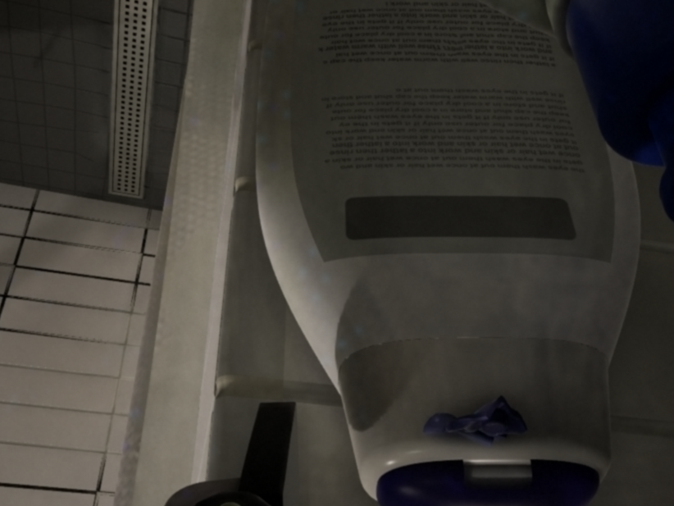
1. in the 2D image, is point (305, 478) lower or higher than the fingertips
Lower.
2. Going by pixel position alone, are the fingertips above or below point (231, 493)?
Above.
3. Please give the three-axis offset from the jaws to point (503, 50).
17 mm to the right; 78 mm up; 82 mm forward.
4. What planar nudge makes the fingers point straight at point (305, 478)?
39 mm to the left; 22 mm down.
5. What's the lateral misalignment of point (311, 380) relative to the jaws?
38 mm to the left.
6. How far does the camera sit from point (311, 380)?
Roughly 208 mm.
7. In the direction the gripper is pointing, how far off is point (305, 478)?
Roughly 15 mm.
